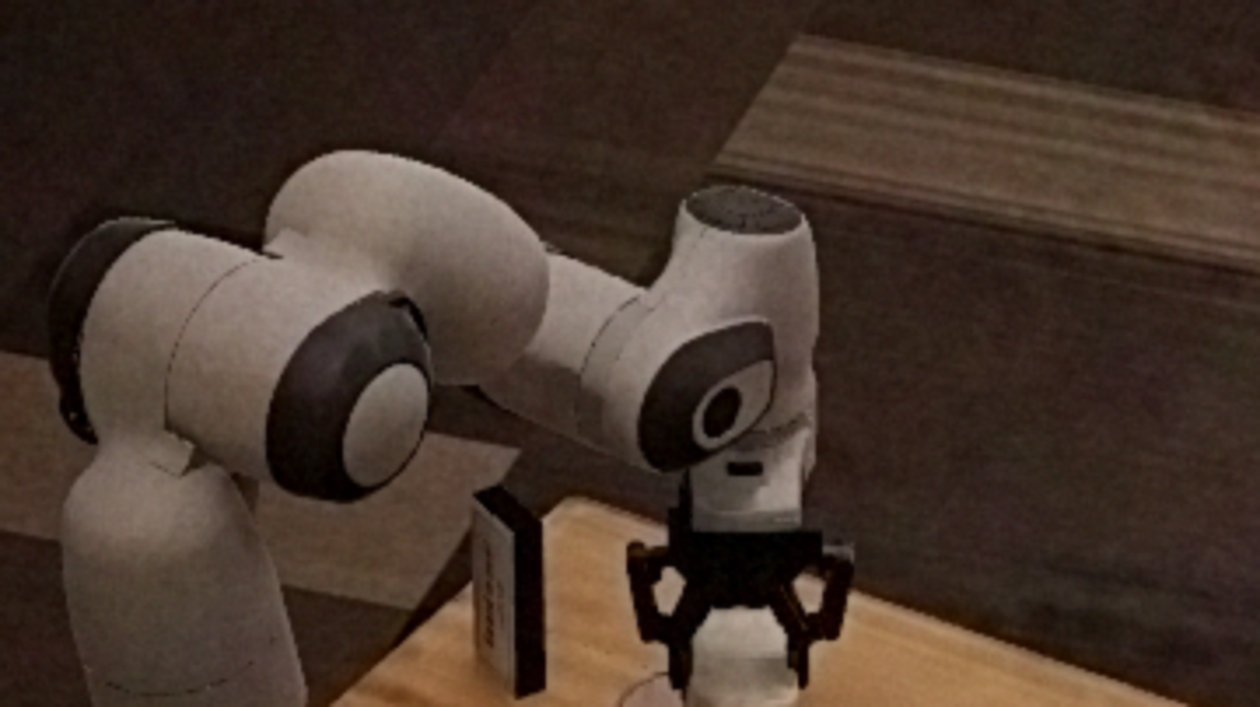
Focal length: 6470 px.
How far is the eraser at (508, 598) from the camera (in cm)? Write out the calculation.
Physical size ≈ 14.3 cm
Endpoints: (505, 487), (511, 696)
Apparent size = √((511 − 505)² + (696 − 487)²) = 209 px
Distance from the camera = focal length × physical size ÷ apparent size = 6470 × 14.3 ÷ 209 = 442.7 cm
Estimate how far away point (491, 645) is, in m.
4.297
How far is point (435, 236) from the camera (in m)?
3.418
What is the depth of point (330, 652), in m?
5.203
